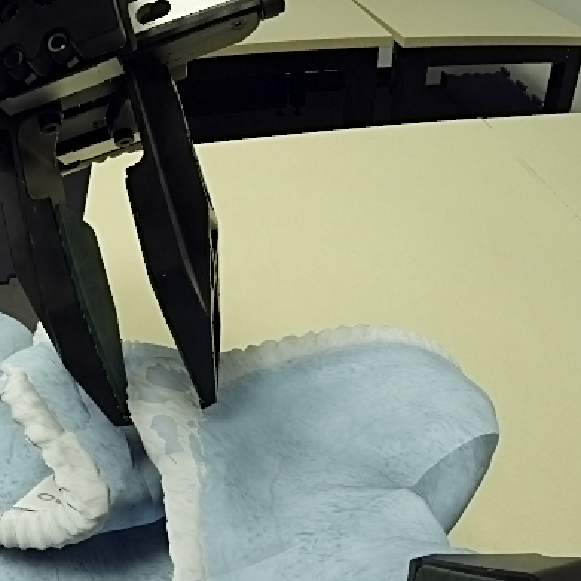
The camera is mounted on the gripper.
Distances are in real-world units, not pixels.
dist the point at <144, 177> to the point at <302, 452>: 3.0 inches
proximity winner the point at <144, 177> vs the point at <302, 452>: the point at <144, 177>
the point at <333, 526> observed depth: 4.0 inches
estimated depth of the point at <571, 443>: 16.0 inches
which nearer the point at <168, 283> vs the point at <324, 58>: the point at <168, 283>
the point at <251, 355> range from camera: 5.7 inches
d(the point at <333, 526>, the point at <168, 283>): 2.3 inches
